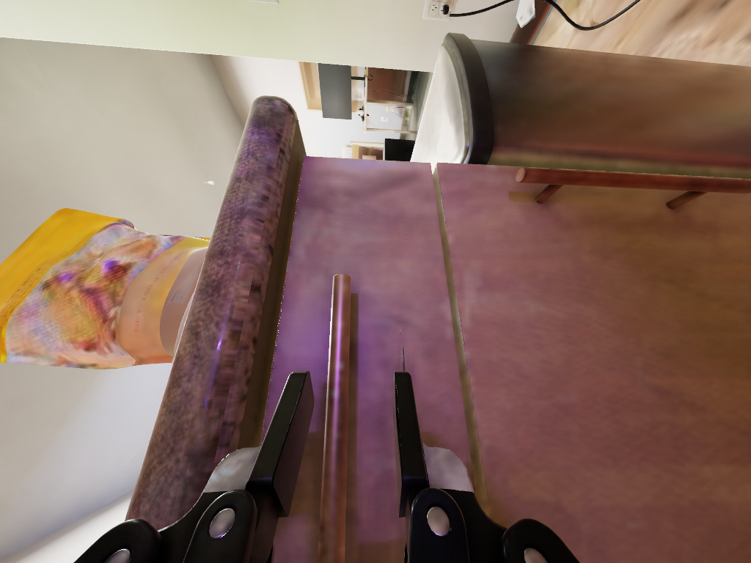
Relative to the gripper, the surface at <298, 300> is on the left.
The remaining forward travel before the fingers are even with the surface at <415, 365> is 1.5 in.
For the jaws to point directly at the surface at <182, 243>, the camera frame direction is up.
Centering the tool tip on the surface at <182, 243> calls for a sideways translation of 6.3 in left.
